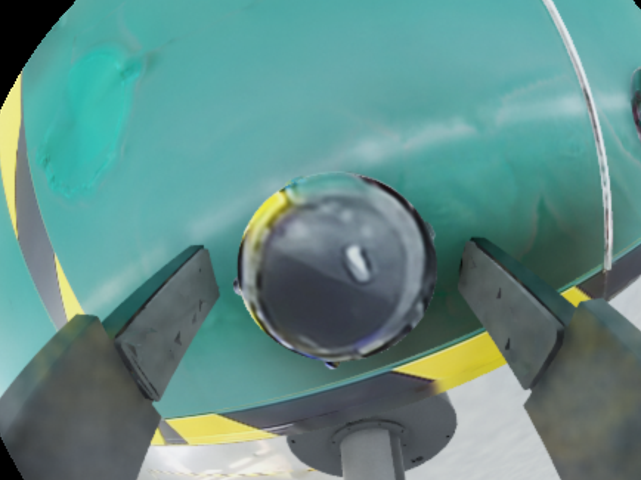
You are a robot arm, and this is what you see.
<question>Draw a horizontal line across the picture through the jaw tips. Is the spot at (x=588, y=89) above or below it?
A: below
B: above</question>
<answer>B: above</answer>
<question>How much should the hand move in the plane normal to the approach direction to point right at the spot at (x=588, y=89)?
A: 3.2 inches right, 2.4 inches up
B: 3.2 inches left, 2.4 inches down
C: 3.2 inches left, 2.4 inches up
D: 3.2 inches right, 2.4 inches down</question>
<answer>A: 3.2 inches right, 2.4 inches up</answer>
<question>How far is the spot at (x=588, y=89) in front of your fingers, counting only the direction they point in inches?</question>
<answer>0.2 inches</answer>
